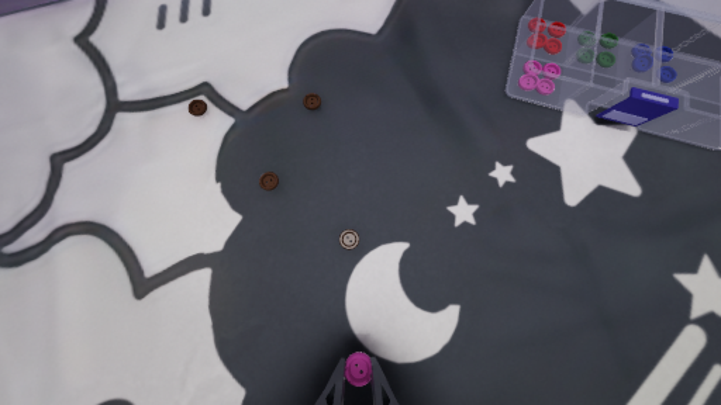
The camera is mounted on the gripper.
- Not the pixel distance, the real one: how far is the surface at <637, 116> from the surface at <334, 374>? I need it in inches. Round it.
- about 8 in
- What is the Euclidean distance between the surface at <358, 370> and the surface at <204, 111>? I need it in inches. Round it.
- about 6 in
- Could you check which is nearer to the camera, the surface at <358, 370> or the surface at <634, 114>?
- the surface at <358, 370>
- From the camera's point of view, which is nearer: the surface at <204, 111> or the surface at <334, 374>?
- the surface at <334, 374>
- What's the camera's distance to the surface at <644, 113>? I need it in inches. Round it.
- about 5 in
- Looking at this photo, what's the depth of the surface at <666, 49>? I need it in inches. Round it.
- about 6 in
